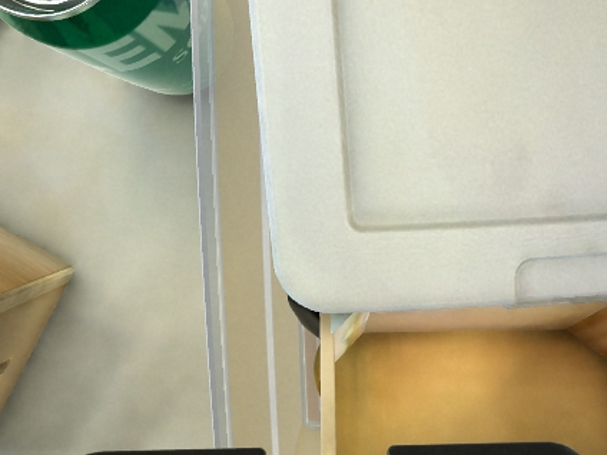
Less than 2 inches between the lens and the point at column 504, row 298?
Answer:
no
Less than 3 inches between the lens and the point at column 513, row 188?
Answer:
no
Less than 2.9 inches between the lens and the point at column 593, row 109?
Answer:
no
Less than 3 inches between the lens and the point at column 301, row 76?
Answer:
no
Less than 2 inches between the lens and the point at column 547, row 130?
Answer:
no
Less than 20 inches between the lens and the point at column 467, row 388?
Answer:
yes
